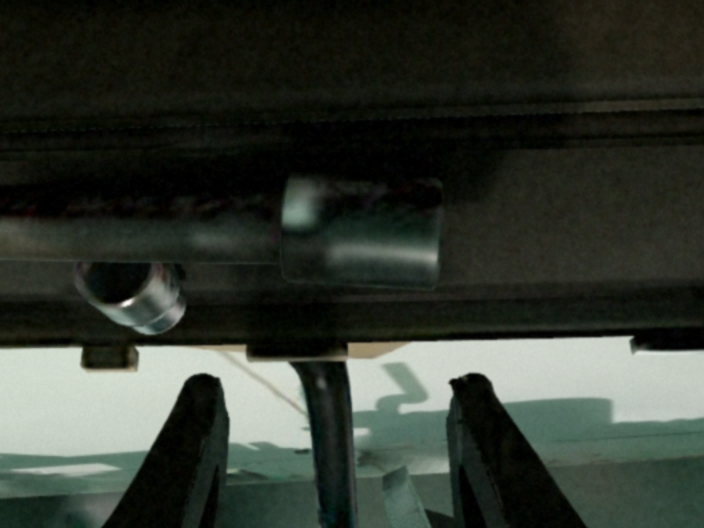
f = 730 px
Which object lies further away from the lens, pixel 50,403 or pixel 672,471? pixel 672,471
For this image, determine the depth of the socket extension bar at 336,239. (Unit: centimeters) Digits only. 16.5
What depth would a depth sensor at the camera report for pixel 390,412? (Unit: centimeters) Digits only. 56.0
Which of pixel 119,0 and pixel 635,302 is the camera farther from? pixel 635,302
